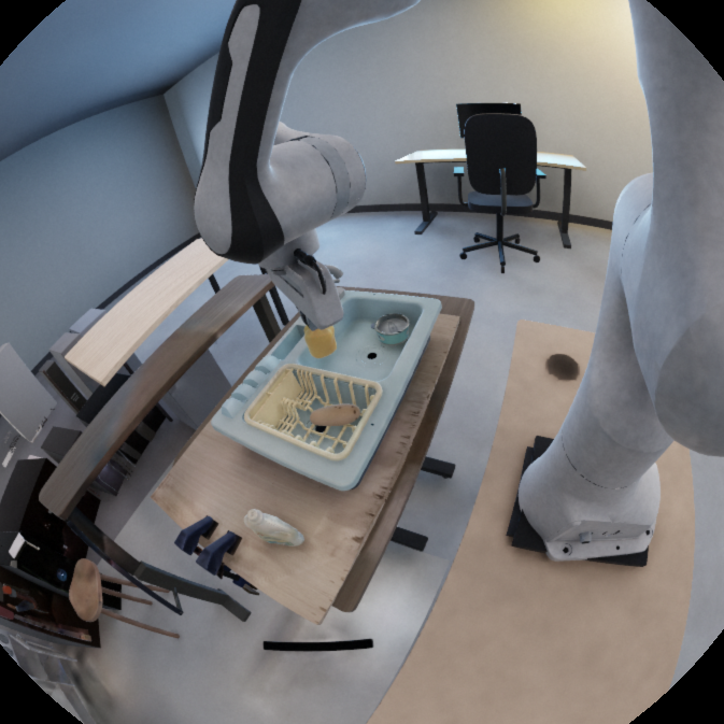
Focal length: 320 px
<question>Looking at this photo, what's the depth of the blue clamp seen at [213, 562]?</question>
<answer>33.2cm</answer>
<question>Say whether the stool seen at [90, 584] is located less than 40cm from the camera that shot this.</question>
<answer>No</answer>
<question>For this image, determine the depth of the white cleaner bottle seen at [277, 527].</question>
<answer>33.1cm</answer>
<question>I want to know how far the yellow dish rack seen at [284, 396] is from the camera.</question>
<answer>49.1cm</answer>
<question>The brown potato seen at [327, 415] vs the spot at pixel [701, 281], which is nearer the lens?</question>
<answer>The spot at pixel [701, 281]</answer>
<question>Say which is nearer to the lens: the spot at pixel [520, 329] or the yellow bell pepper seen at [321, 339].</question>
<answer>The yellow bell pepper seen at [321, 339]</answer>
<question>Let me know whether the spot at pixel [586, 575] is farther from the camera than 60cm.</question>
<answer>No</answer>
